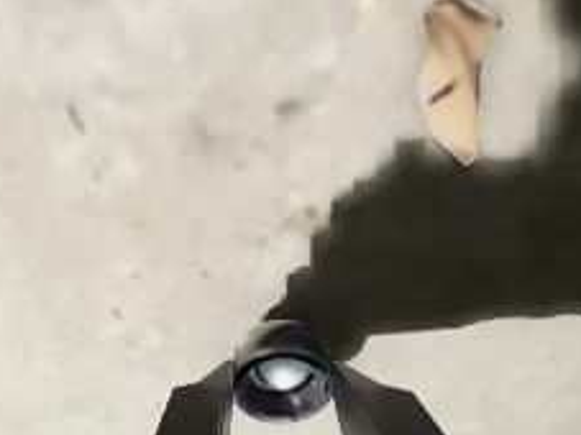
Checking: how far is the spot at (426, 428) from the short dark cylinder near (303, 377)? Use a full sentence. From the spot at (426, 428) to the short dark cylinder near (303, 377) it is 0.062 meters.
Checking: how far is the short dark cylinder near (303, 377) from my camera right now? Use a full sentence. From the lens, the short dark cylinder near (303, 377) is about 0.133 meters away.
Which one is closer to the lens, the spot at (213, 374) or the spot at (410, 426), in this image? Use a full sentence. Of the spot at (213, 374) and the spot at (410, 426), the one in front from the camera's view is the spot at (410, 426).
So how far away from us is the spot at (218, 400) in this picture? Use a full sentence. From where the picture was taken, the spot at (218, 400) is about 0.083 meters away.
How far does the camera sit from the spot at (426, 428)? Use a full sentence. The spot at (426, 428) lies at roughly 0.077 meters from the camera.
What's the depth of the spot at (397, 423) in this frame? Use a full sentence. The depth at the spot at (397, 423) is 0.078 meters.
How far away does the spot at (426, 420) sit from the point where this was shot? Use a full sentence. The distance between the camera and the spot at (426, 420) comes out to 0.080 meters.
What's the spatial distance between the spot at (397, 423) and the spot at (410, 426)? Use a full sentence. Measured point to point, the spot at (397, 423) and the spot at (410, 426) are 0.002 meters apart.
